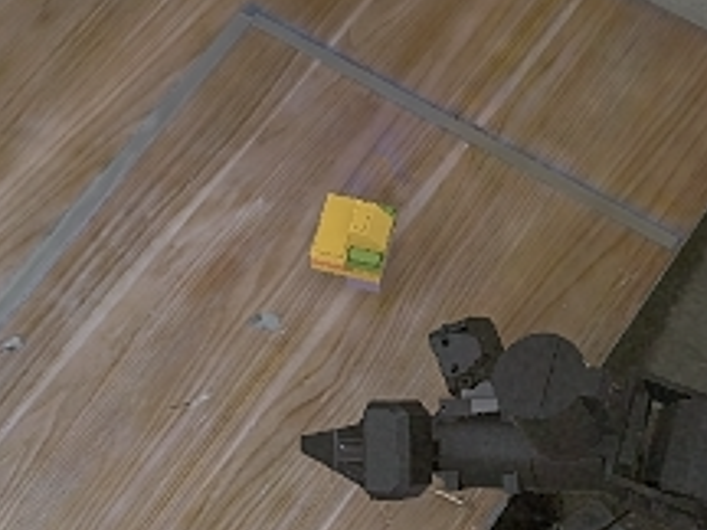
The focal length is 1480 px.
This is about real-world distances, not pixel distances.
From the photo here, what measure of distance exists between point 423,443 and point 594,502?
1241 mm

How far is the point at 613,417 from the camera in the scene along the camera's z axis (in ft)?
2.91

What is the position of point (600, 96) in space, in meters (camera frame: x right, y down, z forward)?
(0.237, -0.163, 1.445)

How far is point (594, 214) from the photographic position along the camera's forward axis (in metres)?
1.39

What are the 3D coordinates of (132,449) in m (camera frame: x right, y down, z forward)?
(-0.194, 0.162, 1.290)

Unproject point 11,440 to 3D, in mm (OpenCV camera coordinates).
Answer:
(-303, 155, 1295)

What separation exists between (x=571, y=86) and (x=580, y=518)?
85.4cm

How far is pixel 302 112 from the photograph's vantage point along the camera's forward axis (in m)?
1.44

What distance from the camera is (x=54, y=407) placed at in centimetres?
130.8

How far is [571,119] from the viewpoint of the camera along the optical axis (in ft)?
4.71

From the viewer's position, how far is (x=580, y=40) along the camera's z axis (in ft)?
4.84

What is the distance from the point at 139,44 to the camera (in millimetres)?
1482

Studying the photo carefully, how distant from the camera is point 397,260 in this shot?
1.37 meters

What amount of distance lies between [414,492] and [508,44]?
66.1cm

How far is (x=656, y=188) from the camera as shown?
1400 mm
